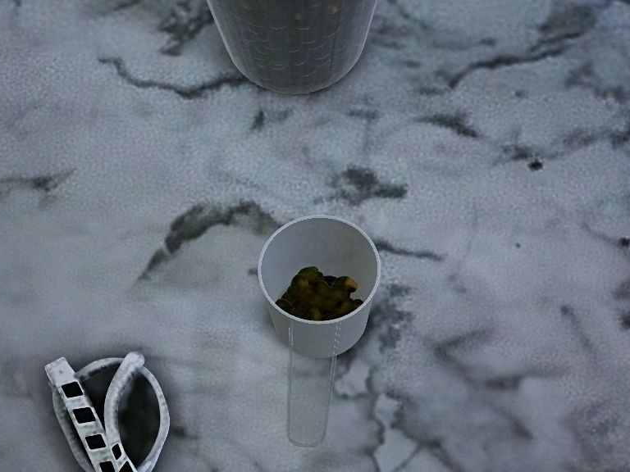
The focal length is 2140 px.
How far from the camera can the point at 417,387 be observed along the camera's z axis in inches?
33.72

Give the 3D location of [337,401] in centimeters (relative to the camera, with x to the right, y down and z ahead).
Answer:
(0.9, 6.6, 85.5)

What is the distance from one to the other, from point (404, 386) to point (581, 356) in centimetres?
7.2

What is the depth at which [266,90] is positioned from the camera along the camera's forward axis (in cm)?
91.2

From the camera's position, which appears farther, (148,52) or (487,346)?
(148,52)

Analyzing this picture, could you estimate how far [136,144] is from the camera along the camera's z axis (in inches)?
35.58

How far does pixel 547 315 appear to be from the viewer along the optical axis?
0.867 m

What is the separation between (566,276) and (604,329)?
2.7cm

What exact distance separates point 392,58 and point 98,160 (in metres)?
0.133

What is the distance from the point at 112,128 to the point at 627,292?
0.743 feet

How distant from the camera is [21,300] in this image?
0.877 meters

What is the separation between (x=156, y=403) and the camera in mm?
851

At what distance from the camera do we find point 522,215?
2.904 ft

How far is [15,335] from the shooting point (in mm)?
871

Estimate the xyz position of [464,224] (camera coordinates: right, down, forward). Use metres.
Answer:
(0.062, -0.005, 0.884)
